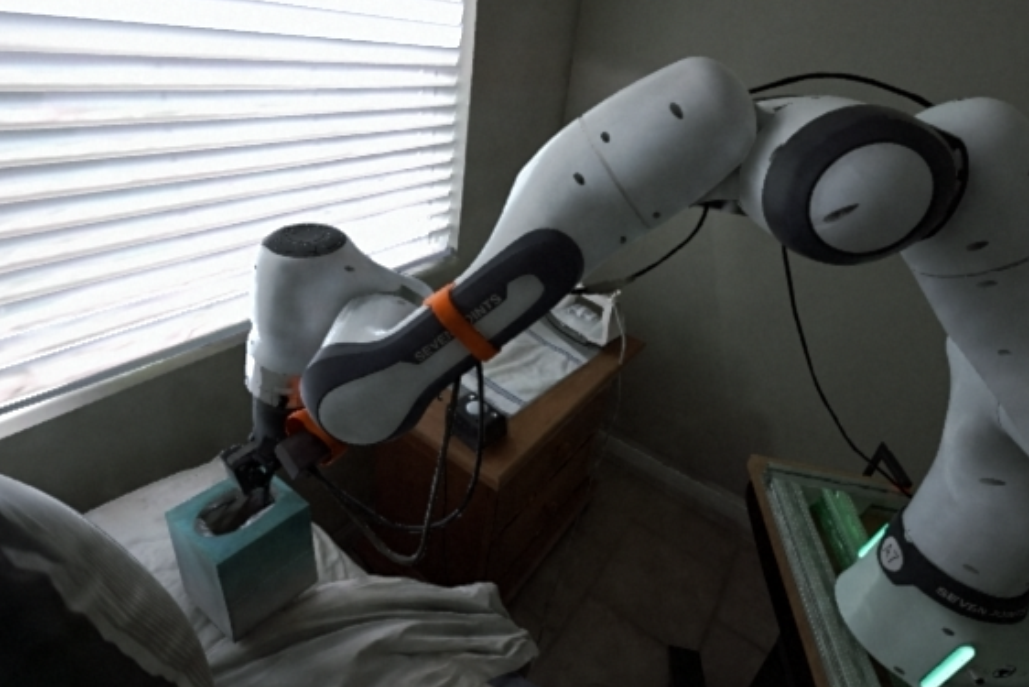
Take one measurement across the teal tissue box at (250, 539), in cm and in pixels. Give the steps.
Real size ≈ 18.0 cm
Endpoints: (184, 589), (305, 500)
Size in pixels = √((305 - 184)² + (589 - 500)²) = 150 px
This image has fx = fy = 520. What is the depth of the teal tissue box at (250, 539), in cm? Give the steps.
Distance from the camera = focal length × real size / size in pixels = 520 × 18.0 / 150 = 62.4 cm
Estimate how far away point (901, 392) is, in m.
1.255
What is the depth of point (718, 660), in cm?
130.1
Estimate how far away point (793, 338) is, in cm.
136.5
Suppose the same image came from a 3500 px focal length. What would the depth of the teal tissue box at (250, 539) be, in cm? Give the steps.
Distance from the camera = focal length × real size / size in pixels = 3500 × 18.0 / 150 = 420.0 cm
